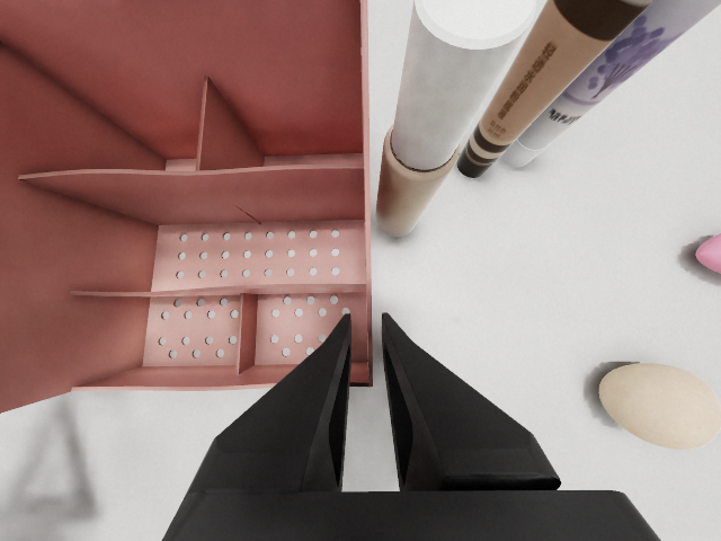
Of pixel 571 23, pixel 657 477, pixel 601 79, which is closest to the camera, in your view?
pixel 571 23

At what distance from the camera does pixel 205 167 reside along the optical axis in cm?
10.6

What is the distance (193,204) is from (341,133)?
104 mm

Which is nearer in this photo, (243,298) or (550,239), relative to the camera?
(243,298)

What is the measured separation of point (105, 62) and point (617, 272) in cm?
32.3

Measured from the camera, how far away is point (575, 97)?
0.369 ft

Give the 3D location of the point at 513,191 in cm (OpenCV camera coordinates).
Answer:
(11.5, -6.0, 16.4)

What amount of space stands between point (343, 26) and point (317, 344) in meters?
0.17

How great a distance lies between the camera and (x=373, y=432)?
0.14 metres

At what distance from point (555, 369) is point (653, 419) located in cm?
4.1

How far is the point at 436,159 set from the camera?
0.253 ft

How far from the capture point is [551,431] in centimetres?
14.0

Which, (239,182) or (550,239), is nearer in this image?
(239,182)

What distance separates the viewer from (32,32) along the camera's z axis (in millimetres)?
91

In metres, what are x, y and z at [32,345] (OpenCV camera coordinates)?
(-0.152, 0.035, 0.101)

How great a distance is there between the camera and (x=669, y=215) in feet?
0.52

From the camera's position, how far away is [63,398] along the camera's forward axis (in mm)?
150
